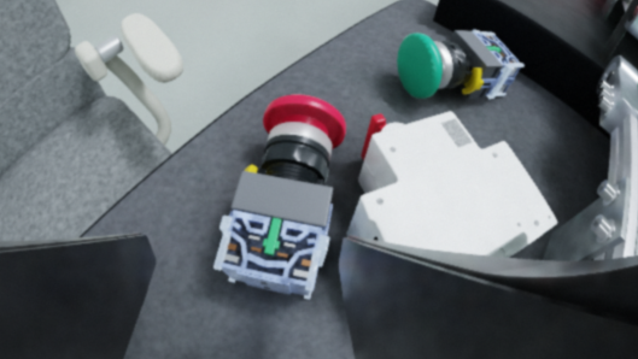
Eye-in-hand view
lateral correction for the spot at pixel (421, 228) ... Right
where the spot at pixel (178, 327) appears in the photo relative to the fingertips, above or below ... Below
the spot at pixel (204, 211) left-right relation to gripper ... Left
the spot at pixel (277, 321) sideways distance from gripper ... 9mm right
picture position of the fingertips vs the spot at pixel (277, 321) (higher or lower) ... Higher
